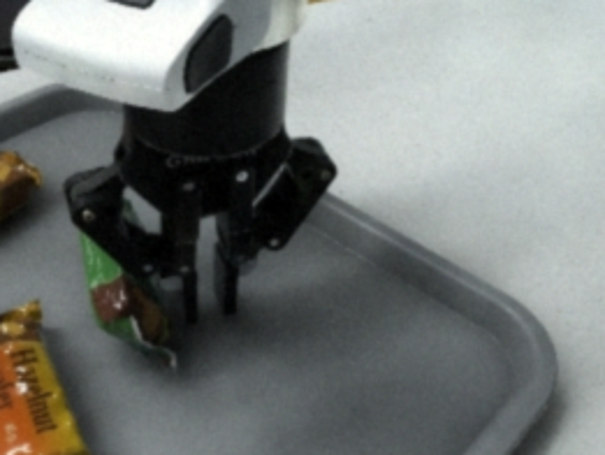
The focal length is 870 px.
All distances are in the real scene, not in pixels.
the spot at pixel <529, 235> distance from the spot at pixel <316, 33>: 30 centimeters.
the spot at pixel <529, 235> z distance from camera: 56 centimeters.
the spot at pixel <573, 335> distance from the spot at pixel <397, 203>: 15 centimeters.
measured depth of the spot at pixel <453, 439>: 44 centimeters.
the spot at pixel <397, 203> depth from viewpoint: 58 centimeters.
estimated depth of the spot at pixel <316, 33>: 76 centimeters.
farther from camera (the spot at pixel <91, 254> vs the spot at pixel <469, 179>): The spot at pixel <469, 179>.
